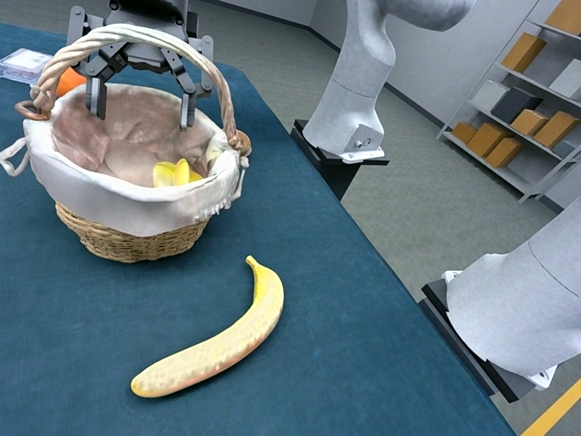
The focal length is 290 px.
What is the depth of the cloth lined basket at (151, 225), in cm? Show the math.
Physical span ≈ 20.6 cm
Edges: (60, 218), (208, 60)
Apparent span = √((208 - 60)² + (218 - 60)²) = 216 px
Distance from the camera = focal length · physical span / apparent span = 290 · 20.6 / 216 = 27.7 cm
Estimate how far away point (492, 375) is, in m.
0.39
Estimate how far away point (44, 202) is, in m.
0.36
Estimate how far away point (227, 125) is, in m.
0.34
